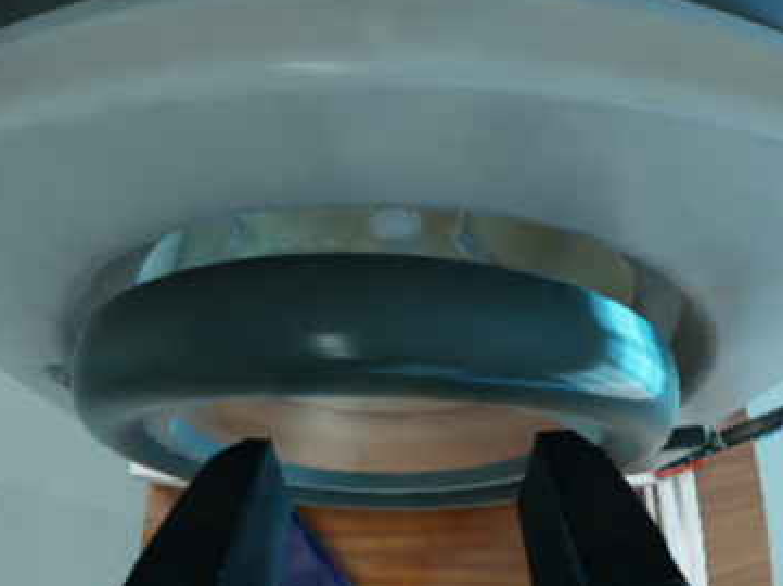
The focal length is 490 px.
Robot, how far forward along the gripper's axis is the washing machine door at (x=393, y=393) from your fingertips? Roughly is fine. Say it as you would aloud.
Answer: One centimetre
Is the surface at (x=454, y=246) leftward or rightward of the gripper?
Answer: Right
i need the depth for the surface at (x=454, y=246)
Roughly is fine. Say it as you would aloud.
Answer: Twenty-nine centimetres
